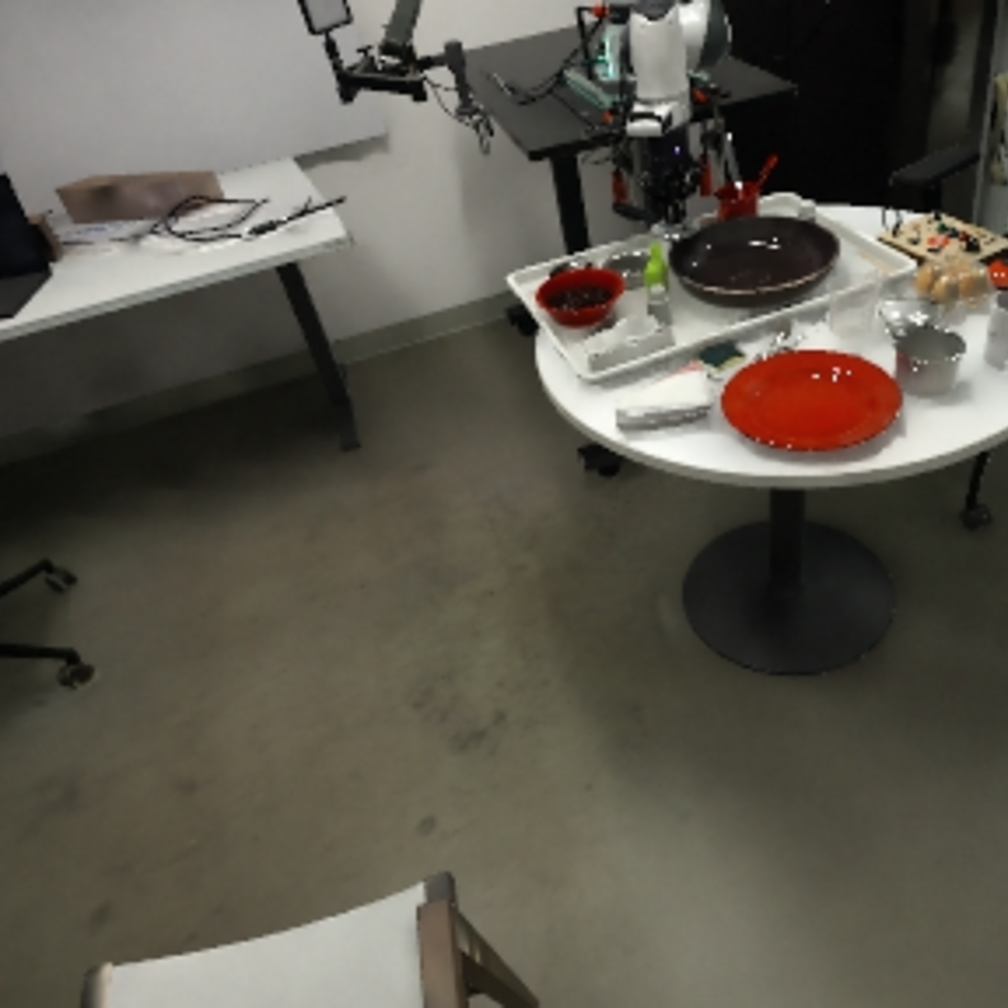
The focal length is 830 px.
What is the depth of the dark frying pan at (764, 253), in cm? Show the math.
Real size ~ 30.7 cm
Edges: (672, 272), (839, 251)
Apparent size = sqrt((839 - 672)**2 + (272 - 251)**2) = 168 px
Depth = focal length * real size / apparent size = 830 * 30.7 / 168 = 151.7 cm
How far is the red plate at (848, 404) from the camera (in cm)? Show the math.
Real size ~ 25.7 cm
Edges: (721, 400), (902, 400)
Apparent size = 902 - 721 = 181 px
Depth = focal length * real size / apparent size = 830 * 25.7 / 181 = 117.9 cm
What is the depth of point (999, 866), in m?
1.418
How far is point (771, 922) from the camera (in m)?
1.399
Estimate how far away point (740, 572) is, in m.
1.977
